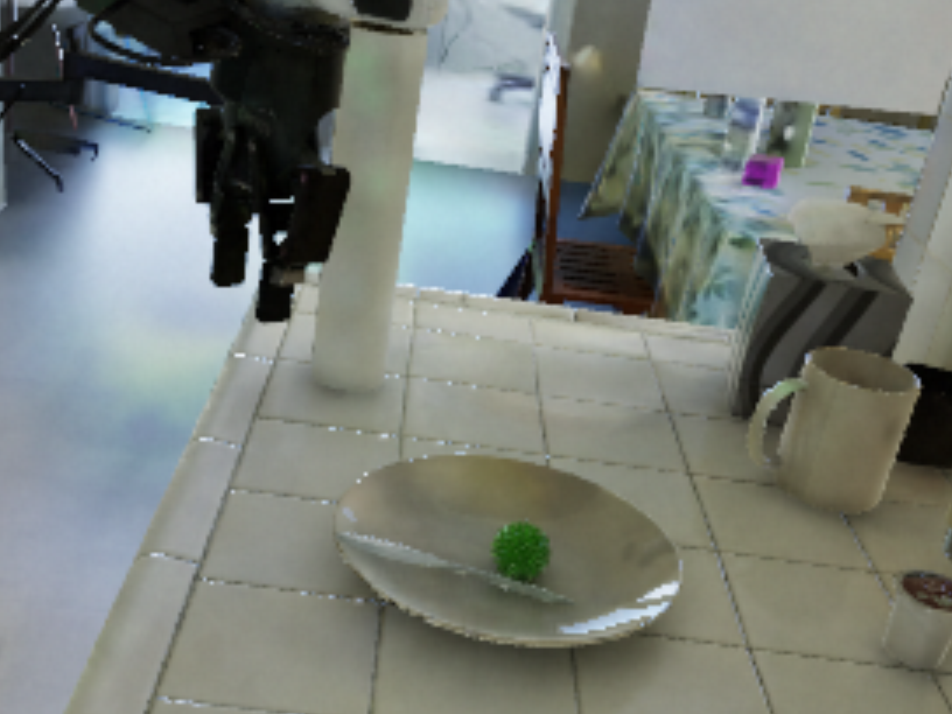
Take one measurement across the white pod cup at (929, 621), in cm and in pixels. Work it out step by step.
Real size ~ 5.8 cm
Edges: (921, 668), (938, 574)
Size in pixels = sqrt((938 - 921)**2 + (668 - 574)**2) = 96 px
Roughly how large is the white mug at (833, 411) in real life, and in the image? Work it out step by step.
Real size ~ 12.5 cm
Edges: (801, 500), (856, 350)
Size in pixels = sqrt((856 - 801)**2 + (500 - 350)**2) = 160 px
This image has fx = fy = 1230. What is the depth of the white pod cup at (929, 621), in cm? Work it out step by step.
Distance = focal length * real size / size in pixels = 1230 * 5.8 / 96 = 74.3 cm
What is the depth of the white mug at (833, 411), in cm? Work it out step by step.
Distance = focal length * real size / size in pixels = 1230 * 12.5 / 160 = 96.1 cm
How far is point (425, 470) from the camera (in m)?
0.836
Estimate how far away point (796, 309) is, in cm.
99.4
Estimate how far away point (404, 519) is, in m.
0.802
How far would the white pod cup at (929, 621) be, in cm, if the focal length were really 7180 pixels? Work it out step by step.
Distance = focal length * real size / size in pixels = 7180 * 5.8 / 96 = 433.8 cm
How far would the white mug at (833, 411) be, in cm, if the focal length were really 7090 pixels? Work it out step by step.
Distance = focal length * real size / size in pixels = 7090 * 12.5 / 160 = 553.9 cm
